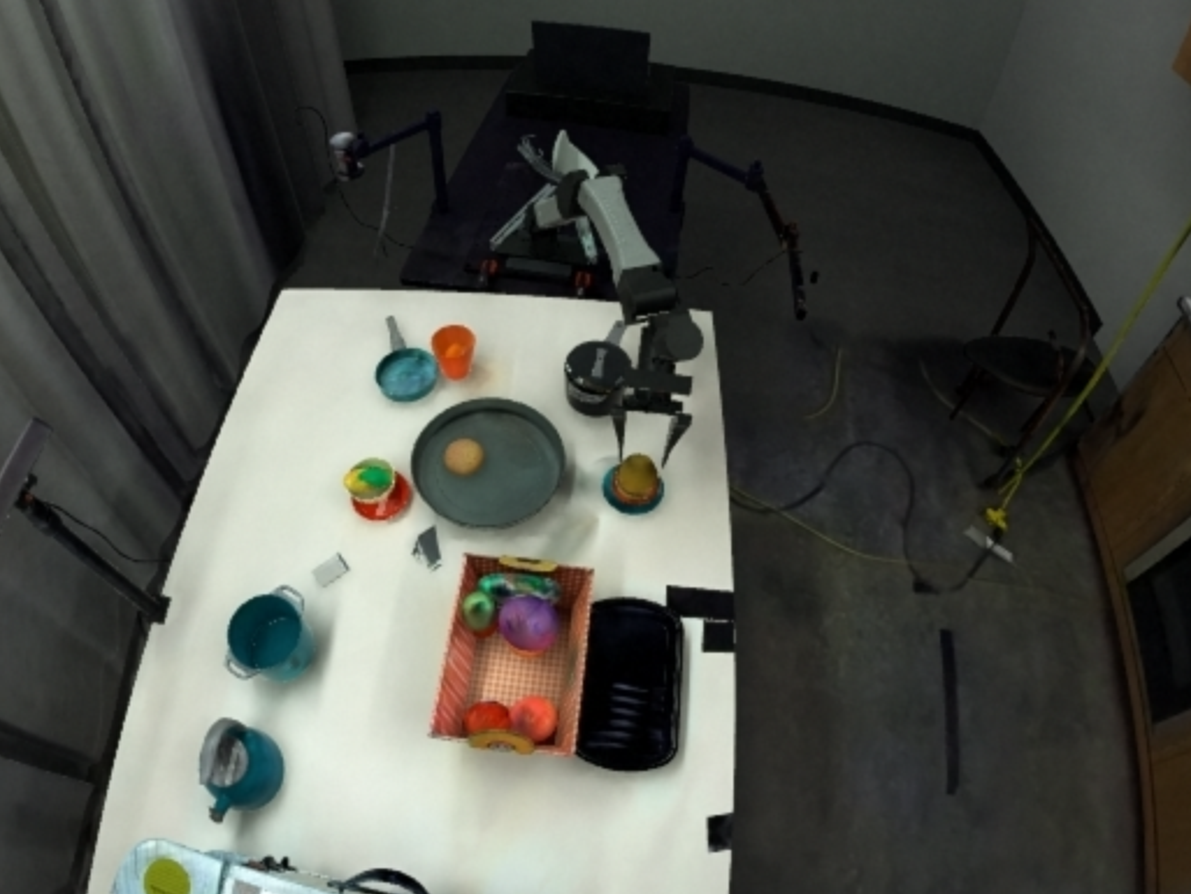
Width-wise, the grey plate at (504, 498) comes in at 9.8 inches.
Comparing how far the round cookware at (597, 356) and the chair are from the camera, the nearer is the round cookware.
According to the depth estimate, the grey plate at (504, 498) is 42.5 inches from the camera.
